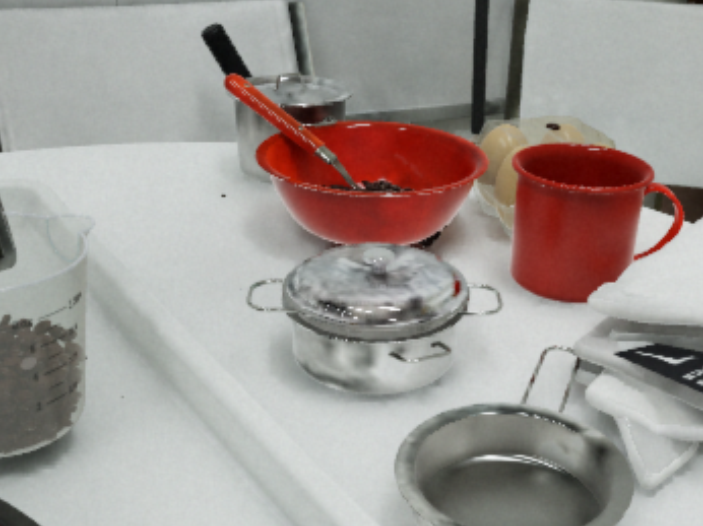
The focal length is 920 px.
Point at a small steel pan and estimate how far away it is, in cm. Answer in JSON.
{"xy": [488, 510], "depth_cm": 40.2}
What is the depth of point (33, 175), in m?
0.728
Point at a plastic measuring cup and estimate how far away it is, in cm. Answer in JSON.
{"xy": [27, 380], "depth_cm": 37.4}
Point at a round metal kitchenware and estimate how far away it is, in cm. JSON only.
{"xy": [411, 277], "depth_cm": 48.4}
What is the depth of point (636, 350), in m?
0.461
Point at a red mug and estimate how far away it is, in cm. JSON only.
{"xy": [582, 218], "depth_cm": 55.6}
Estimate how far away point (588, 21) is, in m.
1.535
